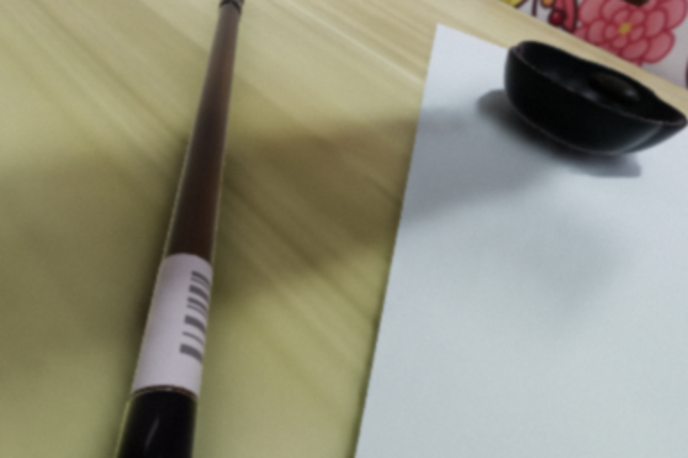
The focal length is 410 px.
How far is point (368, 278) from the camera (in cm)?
8.4
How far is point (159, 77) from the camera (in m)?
0.119
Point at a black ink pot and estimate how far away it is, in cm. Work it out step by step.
Location: (589, 123)
Endpoints: (502, 74), (669, 137)
Size in pixels = sqrt((669 - 502)^2 + (137 - 74)^2) = 178 px
Actual size ≈ 6.2 cm
Depth = focal length * actual size / size in pixels = 410 * 6.2 / 178 = 14.3 cm
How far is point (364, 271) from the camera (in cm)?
8.5
